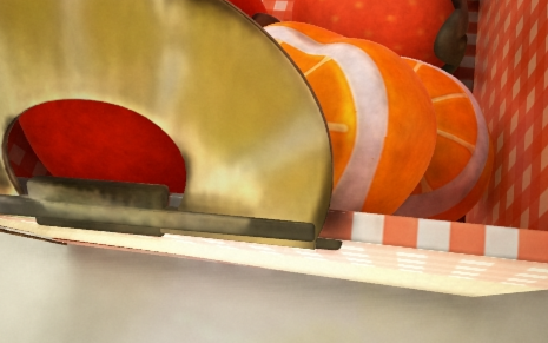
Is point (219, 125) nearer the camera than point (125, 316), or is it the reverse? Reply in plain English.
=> That's point (219, 125).
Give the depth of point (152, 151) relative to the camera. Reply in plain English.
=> Roughly 15.5 cm.
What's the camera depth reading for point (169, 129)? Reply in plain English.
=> About 9.7 cm from the camera.
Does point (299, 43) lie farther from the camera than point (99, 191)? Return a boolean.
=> True
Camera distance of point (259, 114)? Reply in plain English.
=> 9.3 cm from the camera.
